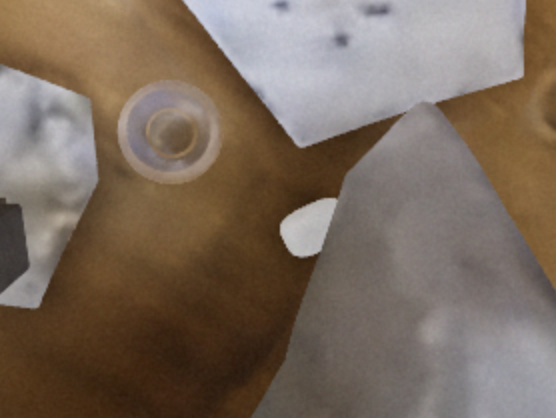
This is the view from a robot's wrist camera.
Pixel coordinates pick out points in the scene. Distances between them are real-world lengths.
A straight line from the spot at [355, 313] to the spot at [321, 135] would be 55 mm long.
The distance separating the spot at [329, 263] and the spot at [273, 107] is roughly 48 mm.
The distance from the camera to the spot at [273, 107] is 158 mm.
From the spot at [305, 387] to the spot at [77, 121] it is 86 mm.
The distance between the lens and the spot at [427, 145] is 131 mm.
The distance from the camera to the spot at [305, 387] comes out to 120 mm.
Between the spot at [77, 121] and the spot at [329, 263], the greater distance from the camera belongs to the spot at [77, 121].
The spot at [321, 135] has a depth from the camera of 160 mm.
